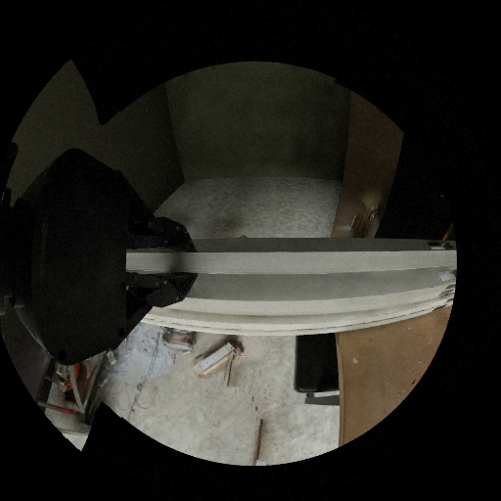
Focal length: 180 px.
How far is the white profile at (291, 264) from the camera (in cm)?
16.4
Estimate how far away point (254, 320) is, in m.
0.22
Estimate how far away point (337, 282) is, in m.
0.21
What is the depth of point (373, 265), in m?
0.15
